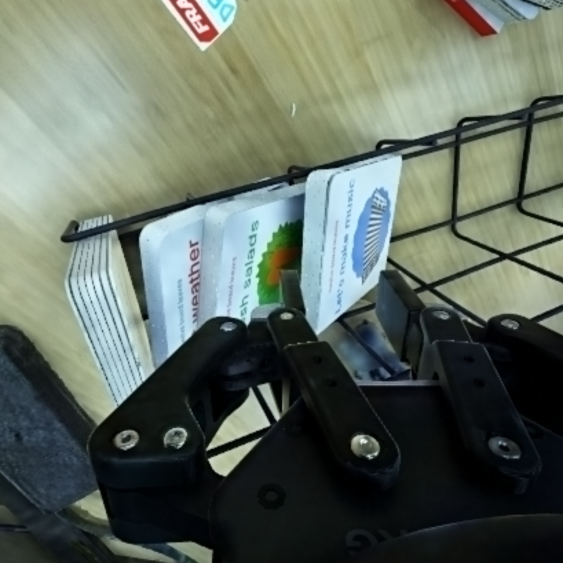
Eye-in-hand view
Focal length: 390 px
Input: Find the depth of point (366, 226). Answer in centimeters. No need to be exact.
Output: 24 centimeters
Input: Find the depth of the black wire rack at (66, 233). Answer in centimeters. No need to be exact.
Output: 18 centimeters
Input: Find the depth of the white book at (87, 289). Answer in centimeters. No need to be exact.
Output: 14 centimeters
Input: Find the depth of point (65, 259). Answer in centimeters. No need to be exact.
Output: 22 centimeters
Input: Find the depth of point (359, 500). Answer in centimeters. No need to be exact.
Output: 7 centimeters
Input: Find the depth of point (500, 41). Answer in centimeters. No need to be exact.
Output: 28 centimeters
